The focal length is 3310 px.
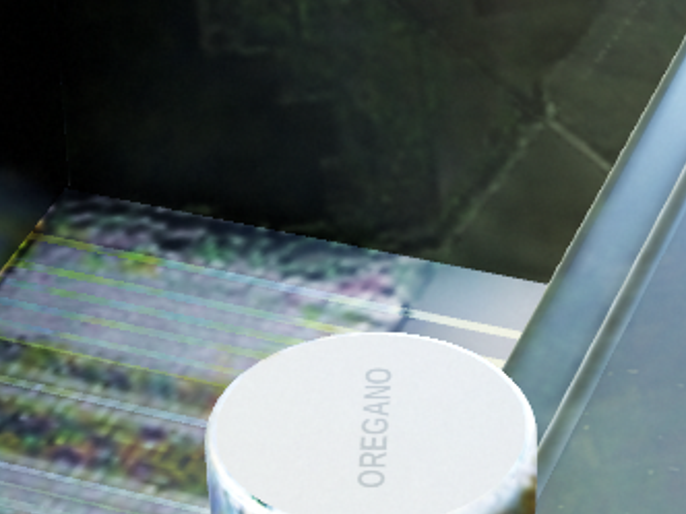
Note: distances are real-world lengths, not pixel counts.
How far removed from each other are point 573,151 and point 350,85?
0.221ft

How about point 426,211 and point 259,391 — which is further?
point 426,211

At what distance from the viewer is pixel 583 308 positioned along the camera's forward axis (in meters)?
0.63

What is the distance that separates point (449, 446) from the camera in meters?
0.44

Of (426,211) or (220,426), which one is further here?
(426,211)

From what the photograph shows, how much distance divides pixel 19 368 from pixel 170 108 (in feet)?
0.31

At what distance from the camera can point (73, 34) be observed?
971 mm

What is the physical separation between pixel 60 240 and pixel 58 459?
10.4 cm

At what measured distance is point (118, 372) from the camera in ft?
3.05

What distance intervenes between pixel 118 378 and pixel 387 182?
0.327ft

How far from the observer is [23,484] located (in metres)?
0.89

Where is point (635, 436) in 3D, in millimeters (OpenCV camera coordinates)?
(52, 32, 587)

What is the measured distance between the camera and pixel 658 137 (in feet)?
2.21

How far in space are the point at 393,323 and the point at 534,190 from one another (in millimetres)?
55

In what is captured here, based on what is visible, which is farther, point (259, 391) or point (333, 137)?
point (333, 137)

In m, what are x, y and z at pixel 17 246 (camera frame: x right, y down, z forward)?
(-0.096, -0.003, 0.979)

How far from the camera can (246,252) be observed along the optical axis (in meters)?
0.98

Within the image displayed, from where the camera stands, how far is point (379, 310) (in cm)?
95.1

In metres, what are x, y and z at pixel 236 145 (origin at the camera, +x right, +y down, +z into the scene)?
(-0.031, -0.033, 0.972)

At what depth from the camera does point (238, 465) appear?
438 millimetres

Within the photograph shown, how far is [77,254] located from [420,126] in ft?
0.37
